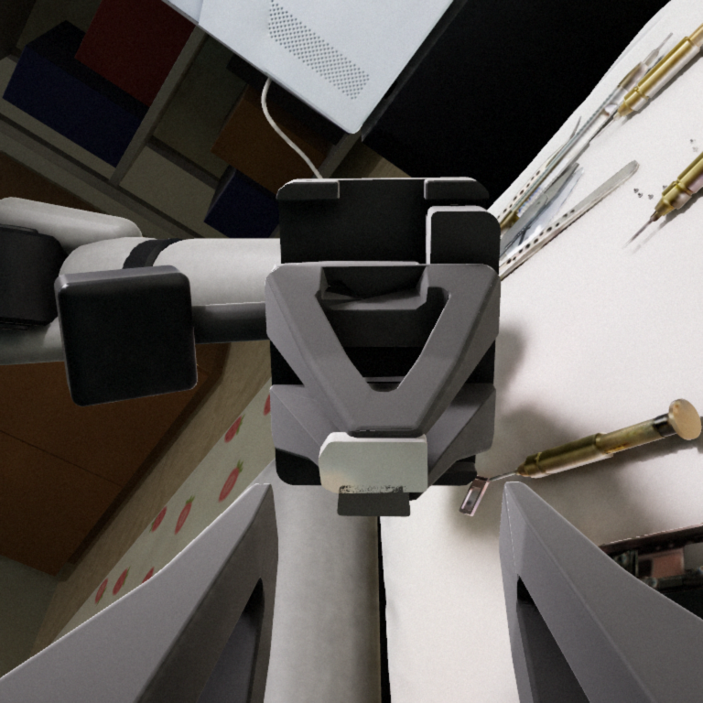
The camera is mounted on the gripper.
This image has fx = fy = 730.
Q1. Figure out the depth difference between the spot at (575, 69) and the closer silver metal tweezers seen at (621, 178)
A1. about 6.9 inches

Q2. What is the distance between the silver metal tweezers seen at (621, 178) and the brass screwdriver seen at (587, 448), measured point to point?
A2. about 6.9 inches

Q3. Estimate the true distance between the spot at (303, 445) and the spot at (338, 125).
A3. about 18.5 inches

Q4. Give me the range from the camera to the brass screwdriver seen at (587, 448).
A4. about 11.9 inches

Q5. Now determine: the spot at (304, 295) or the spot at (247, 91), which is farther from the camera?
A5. the spot at (247, 91)

